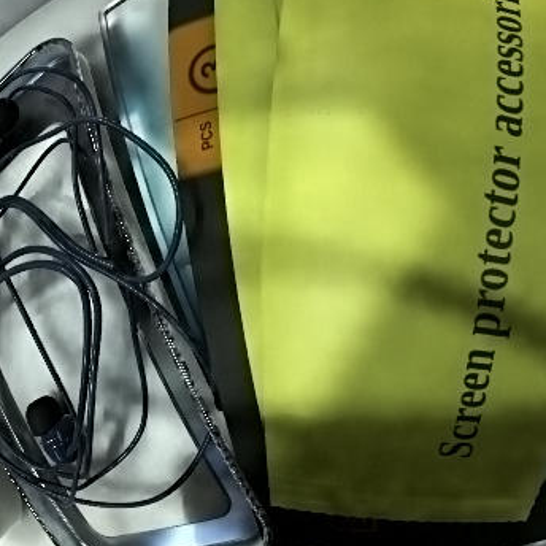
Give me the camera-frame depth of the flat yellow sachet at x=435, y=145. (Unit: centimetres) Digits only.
5
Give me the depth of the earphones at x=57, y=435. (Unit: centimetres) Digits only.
8
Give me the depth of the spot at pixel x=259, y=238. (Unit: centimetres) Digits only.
7
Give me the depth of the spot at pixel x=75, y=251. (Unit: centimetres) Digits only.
7
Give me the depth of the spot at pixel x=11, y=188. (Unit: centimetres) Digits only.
9
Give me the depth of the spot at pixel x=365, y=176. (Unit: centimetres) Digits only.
6
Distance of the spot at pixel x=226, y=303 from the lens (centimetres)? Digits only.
7
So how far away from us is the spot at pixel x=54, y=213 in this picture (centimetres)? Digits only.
9
